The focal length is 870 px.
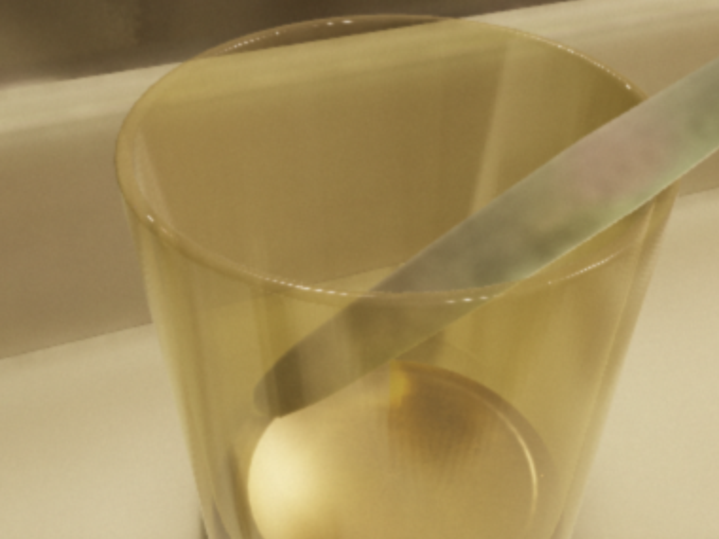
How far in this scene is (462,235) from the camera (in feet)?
0.366

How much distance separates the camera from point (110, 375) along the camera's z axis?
201 millimetres

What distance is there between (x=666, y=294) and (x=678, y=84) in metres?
0.145

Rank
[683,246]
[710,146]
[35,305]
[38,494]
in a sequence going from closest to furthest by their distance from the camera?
[710,146], [38,494], [35,305], [683,246]

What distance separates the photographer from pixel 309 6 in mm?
196

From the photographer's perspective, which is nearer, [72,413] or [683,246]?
[72,413]

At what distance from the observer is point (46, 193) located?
0.184m

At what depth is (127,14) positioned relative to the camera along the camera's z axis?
0.183m

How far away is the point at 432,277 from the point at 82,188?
3.95 inches

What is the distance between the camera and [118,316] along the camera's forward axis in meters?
0.210

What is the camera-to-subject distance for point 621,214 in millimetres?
97

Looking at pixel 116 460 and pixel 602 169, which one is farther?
pixel 116 460

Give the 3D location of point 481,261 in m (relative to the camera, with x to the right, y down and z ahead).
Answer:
(0.015, -0.001, 0.110)

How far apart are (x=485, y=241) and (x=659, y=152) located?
0.026 meters

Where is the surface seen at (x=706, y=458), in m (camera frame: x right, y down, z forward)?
(0.073, 0.040, 0.181)

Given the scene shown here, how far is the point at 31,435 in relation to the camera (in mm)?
187

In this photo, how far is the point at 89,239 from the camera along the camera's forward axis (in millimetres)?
195

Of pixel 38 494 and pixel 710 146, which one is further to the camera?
pixel 38 494

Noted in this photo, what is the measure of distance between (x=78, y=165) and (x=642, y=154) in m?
0.129

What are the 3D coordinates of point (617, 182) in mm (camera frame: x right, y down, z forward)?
(28, -9, 93)

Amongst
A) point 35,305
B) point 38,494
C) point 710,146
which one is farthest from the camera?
point 35,305

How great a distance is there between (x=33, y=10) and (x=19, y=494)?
0.322ft

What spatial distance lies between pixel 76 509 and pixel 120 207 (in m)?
0.065
